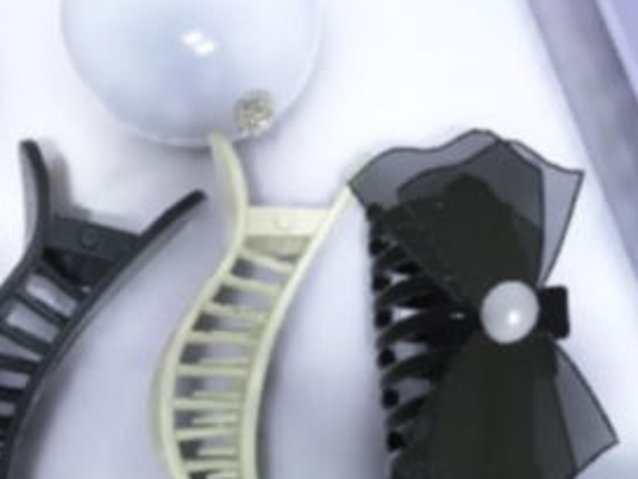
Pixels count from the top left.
Please tell me the depth of the black banana hair clip seen at x=78, y=245 as seen from the camera. I need it in centimeters. Tell me briefly.
Depth: 24.1 centimetres.
How far does the camera sit from the surface at x=109, y=132 (centimeters)? Answer in a sentence.
Its depth is about 27.4 centimetres.
What distance separates the glossy sphere seen at x=242, y=38 from the camera (centimeters)? Answer in a sentence.
I'd say 23.5 centimetres.
What's the camera's distance to the pale yellow-green hair clip seen at x=256, y=240 (centimeters)? Answer in a sentence.
The camera is 24.8 centimetres from the pale yellow-green hair clip seen at x=256, y=240.
camera to the surface at x=252, y=45 distance pls
I need it in centimeters. Tell me briefly.
Around 23.6 centimetres.
